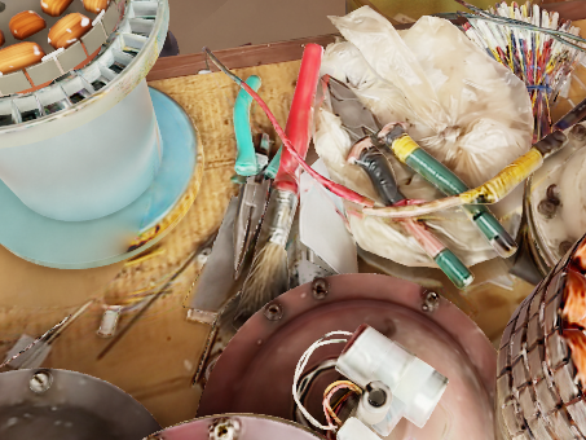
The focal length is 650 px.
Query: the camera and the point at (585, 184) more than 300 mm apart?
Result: yes
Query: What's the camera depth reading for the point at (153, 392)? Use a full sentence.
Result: The distance between the lens and the point at (153, 392) is 425 mm.
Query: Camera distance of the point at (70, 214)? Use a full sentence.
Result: The z-distance from the camera to the point at (70, 214) is 448 mm.
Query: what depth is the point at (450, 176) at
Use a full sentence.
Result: The point at (450, 176) appears at a camera distance of 440 mm.
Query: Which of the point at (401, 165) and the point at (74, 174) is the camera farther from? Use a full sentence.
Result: Between the point at (74, 174) and the point at (401, 165), the one that lies farther from the camera is the point at (401, 165).
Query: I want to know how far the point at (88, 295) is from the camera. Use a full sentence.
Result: The point at (88, 295) lies at roughly 453 mm from the camera.
